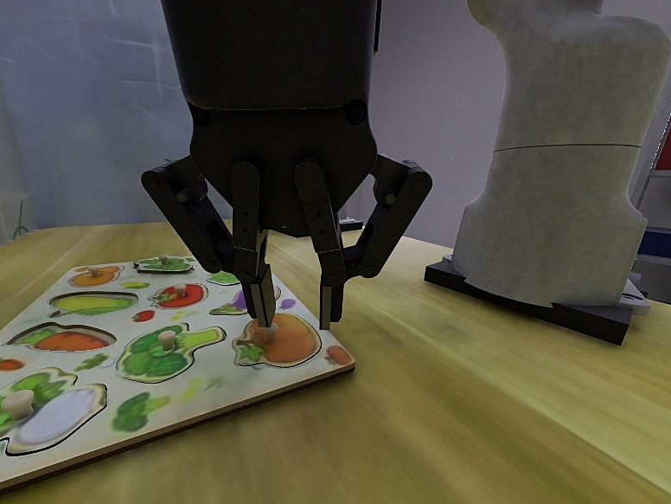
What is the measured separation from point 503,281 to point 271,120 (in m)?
0.27

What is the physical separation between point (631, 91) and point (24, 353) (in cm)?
47.2

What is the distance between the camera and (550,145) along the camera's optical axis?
0.25 m

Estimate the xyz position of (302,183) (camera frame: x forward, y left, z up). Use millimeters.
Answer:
(110, 15, 28)

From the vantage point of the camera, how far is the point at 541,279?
0.847 ft

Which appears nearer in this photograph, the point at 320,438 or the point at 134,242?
the point at 320,438

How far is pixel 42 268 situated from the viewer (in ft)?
1.03

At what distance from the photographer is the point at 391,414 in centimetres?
14.6

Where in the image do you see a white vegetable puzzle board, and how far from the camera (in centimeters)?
[131,416], 12.1 centimeters

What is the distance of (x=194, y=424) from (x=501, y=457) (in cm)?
14.9

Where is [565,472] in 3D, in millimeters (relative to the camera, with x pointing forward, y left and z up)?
(124, -102, -99)

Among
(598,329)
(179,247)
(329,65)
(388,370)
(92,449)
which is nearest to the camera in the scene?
(329,65)

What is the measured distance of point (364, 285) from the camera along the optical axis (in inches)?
12.74

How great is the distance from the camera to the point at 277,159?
0.11 meters

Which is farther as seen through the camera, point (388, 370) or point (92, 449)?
point (388, 370)

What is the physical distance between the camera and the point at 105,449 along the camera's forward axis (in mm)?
106

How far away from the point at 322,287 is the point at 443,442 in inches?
3.82

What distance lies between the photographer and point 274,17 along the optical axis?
7.1 cm
